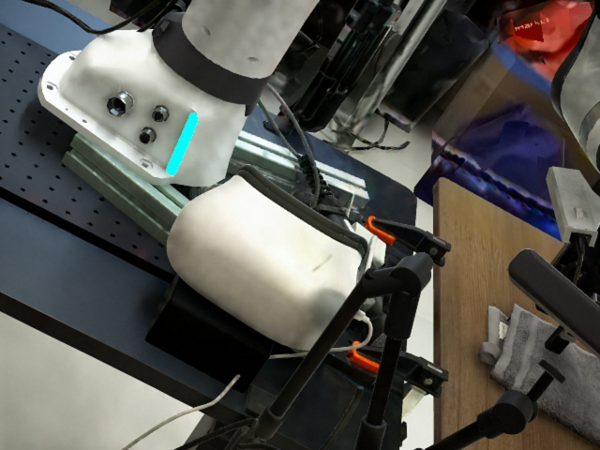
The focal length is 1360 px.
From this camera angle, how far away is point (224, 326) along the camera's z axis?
127.8 cm

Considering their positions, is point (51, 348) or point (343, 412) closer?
point (343, 412)

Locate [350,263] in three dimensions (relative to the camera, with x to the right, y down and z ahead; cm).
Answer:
(4.7, 3.7, 128.0)

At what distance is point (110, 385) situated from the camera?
2334 millimetres

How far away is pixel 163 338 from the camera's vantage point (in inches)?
50.71

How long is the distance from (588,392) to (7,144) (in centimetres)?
74.4

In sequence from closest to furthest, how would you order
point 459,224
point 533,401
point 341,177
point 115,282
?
point 533,401 < point 115,282 < point 341,177 < point 459,224

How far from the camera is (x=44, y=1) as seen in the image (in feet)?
5.150

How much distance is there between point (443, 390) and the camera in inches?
59.03

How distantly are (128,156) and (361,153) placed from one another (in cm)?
214.8

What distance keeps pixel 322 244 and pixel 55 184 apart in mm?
304

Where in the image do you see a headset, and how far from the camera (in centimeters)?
[259,270], 123.7 centimeters

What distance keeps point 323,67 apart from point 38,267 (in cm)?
53.2

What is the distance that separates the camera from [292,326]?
1.251 m

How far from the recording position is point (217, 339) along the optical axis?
50.39 inches

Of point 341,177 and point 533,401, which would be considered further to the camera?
point 341,177

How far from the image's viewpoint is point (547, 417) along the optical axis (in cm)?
156.9

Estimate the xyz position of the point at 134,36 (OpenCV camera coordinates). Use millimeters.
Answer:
(-174, -199, 1428)
